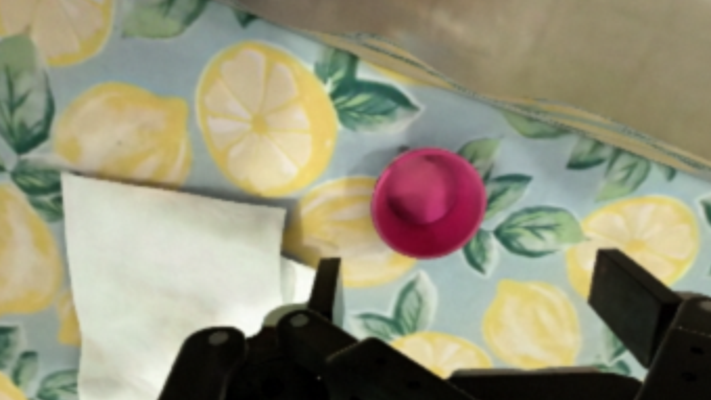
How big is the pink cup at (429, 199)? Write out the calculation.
Physical size: about 5.9 cm
Endpoints: (402, 255), (453, 153)
Size in pixels = sqrt((453 - 402)^2 + (255 - 153)^2) = 114 px
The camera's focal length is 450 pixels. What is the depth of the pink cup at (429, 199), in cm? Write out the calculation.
Distance from the camera = focal length * physical size / size in pixels = 450 * 5.9 / 114 = 23.3 cm
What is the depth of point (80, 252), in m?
0.27
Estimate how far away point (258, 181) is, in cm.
25.9
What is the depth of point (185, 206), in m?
0.25
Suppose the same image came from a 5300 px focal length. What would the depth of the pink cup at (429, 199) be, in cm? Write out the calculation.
Distance from the camera = focal length * physical size / size in pixels = 5300 * 5.9 / 114 = 274.3 cm
